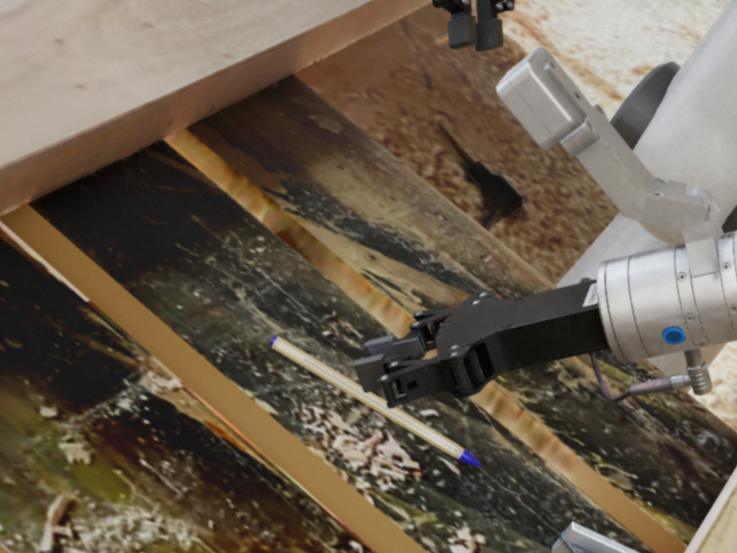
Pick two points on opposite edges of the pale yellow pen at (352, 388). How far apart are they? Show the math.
Physical span ≈ 14.5 cm
Edges: (272, 340), (481, 466)
Span in pixels = √((481 - 272)² + (466 - 340)²) = 244 px
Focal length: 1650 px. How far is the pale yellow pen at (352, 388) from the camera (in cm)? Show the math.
Depth = focal length · physical span / span in pixels = 1650 · 14.5 / 244 = 98.1 cm
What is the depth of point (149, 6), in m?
1.139
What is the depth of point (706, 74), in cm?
127.4
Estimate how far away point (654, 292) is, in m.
0.867
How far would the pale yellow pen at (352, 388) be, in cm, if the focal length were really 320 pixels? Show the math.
Depth = focal length · physical span / span in pixels = 320 · 14.5 / 244 = 19.0 cm
